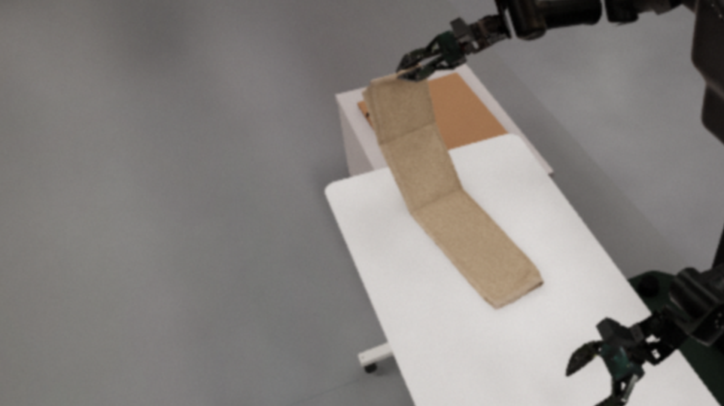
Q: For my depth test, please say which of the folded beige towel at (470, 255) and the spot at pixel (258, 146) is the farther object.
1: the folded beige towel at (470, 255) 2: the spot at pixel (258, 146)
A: 2
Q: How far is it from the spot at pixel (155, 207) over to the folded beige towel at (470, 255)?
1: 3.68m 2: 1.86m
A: 2
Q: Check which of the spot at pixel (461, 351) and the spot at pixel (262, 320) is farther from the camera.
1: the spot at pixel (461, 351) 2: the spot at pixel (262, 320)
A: 2
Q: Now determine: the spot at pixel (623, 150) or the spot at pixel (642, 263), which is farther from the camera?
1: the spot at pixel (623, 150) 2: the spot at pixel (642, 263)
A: 1
